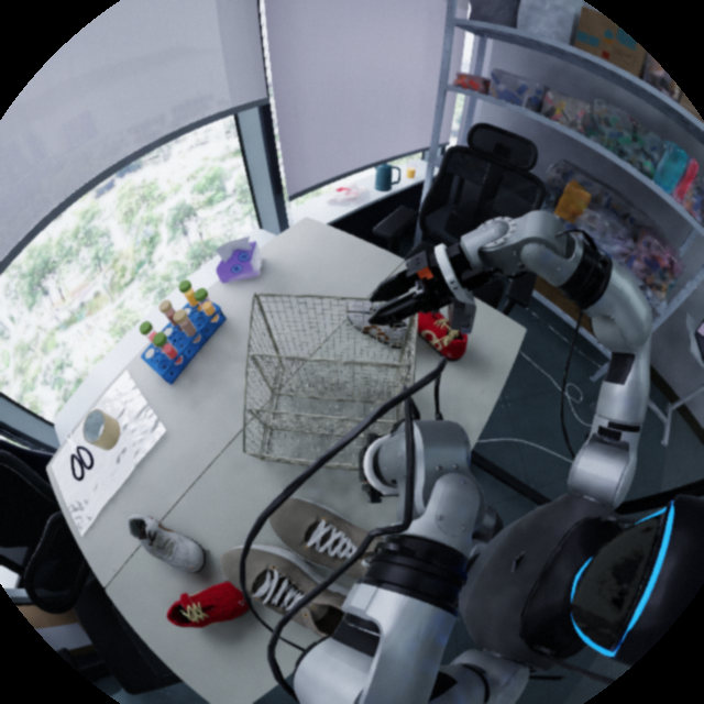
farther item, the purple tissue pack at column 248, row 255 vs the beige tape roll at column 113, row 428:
the purple tissue pack
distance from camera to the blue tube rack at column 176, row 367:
24.4 inches
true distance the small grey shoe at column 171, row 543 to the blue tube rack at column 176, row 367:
16.0 inches
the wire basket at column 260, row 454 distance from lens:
16.4 inches
